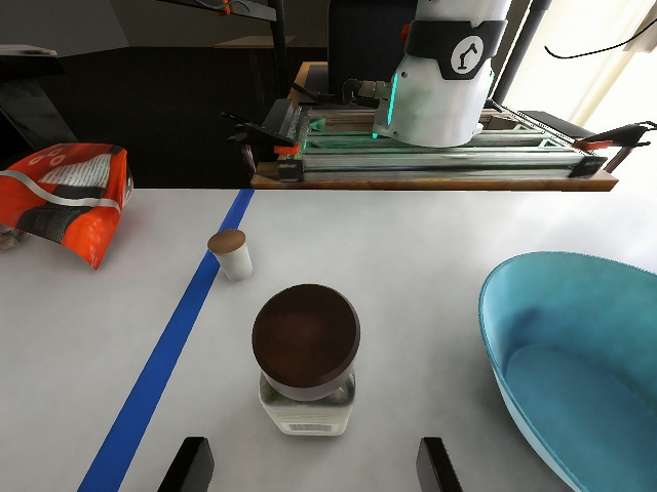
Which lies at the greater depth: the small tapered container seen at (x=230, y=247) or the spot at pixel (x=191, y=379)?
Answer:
the small tapered container seen at (x=230, y=247)
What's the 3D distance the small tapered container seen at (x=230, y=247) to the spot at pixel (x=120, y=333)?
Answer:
11.8 cm
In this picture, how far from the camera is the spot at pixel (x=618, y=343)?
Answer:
17.8 cm
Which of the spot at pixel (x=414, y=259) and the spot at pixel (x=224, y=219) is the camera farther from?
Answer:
the spot at pixel (x=224, y=219)
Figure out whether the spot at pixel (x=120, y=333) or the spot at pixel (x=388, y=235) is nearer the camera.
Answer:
the spot at pixel (x=120, y=333)
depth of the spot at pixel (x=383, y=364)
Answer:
18.5 cm
